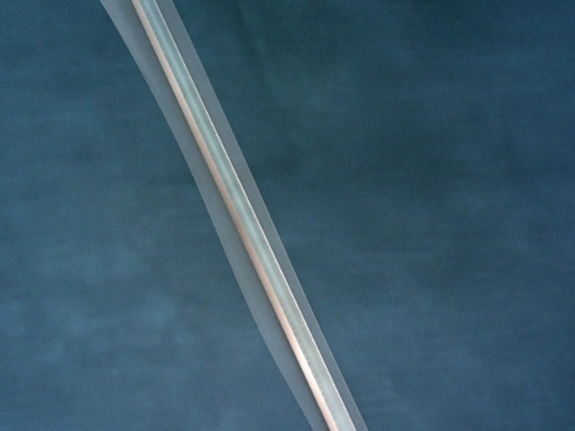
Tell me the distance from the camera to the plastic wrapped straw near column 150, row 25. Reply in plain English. Maybe 518 mm.
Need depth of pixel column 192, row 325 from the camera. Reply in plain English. 484 mm, roughly.
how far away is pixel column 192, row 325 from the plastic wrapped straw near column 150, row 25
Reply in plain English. ~85 mm
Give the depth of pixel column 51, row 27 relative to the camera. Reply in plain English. It's 517 mm away.
